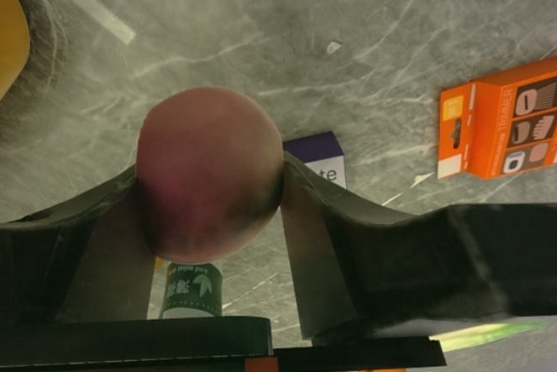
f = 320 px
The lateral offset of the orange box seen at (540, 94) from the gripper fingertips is 25.3 centimetres to the right.
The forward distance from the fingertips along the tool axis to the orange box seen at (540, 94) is 9.3 centimetres.
